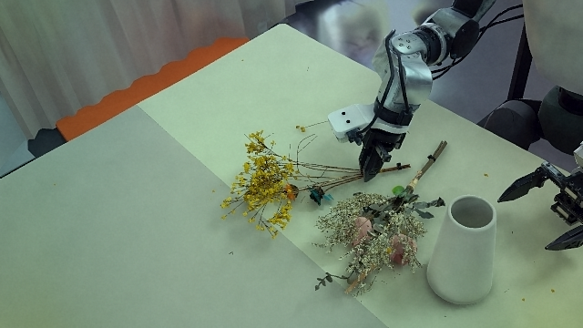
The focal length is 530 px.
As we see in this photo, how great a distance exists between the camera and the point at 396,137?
30.38 inches

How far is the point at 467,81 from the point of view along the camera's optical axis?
87.64 inches

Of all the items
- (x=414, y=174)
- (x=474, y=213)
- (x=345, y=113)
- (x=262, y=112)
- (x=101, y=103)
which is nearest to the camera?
(x=474, y=213)

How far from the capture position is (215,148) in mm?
944

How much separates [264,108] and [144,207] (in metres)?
0.296

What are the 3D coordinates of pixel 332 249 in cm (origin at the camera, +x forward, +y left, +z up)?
(76.3, -5.8, -12.3)

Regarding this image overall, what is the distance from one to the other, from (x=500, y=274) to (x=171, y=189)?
522 mm

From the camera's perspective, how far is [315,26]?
8.753 feet

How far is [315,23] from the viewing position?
2693 millimetres

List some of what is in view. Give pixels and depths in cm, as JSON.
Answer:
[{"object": "flower bouquet", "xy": [318, 191], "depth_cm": 80.7}, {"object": "white vase", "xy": [467, 249], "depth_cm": 61.0}]

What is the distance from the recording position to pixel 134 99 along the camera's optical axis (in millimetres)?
2365

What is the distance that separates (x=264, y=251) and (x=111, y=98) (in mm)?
1840

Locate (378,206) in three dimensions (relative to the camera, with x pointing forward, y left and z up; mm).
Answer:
(809, -133, -65)

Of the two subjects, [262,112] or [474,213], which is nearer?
[474,213]

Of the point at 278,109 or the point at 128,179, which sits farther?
the point at 278,109

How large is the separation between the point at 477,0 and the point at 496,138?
0.741ft

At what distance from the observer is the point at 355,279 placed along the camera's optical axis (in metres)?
0.723

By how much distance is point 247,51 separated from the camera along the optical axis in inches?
45.41
